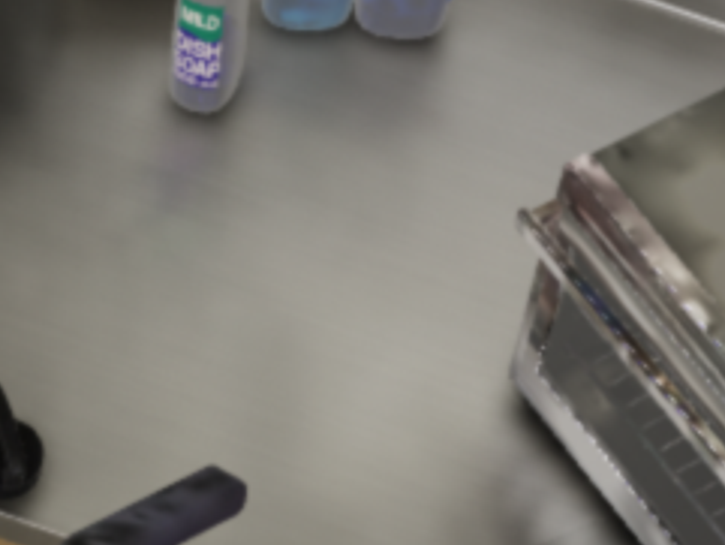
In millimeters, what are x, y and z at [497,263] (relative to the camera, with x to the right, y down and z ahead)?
(117, -8, 3871)

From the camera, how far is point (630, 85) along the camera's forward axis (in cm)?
400.2

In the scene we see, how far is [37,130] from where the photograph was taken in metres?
3.89

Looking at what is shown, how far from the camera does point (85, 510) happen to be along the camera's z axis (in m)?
3.67

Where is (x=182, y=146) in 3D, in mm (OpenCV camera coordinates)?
(-158, -110, 3900)

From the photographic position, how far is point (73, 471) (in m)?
3.69

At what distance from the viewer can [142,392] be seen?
3.75 metres

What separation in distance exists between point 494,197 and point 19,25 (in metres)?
0.45

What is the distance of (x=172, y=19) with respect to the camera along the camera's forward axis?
397.9 cm

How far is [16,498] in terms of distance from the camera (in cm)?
367.4

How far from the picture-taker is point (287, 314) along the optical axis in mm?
3812
